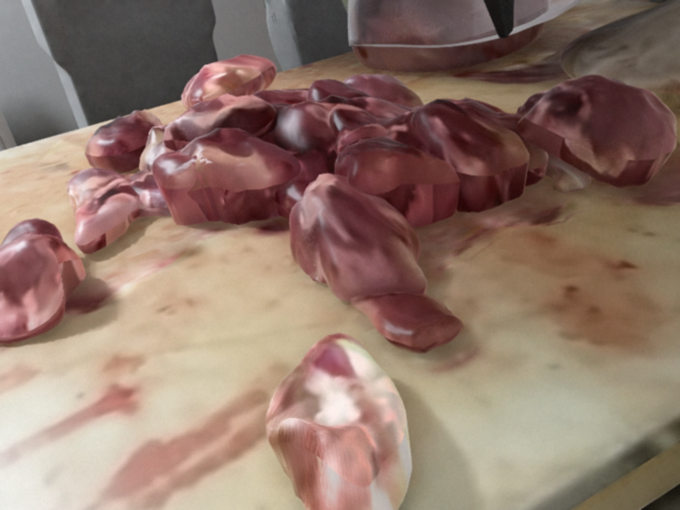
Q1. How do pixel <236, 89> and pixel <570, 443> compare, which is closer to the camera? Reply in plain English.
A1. Pixel <570, 443>, it seems.

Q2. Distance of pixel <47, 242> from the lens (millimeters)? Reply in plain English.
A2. Roughly 267 mm from the viewpoint.

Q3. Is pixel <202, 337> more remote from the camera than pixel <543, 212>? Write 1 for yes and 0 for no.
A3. 0

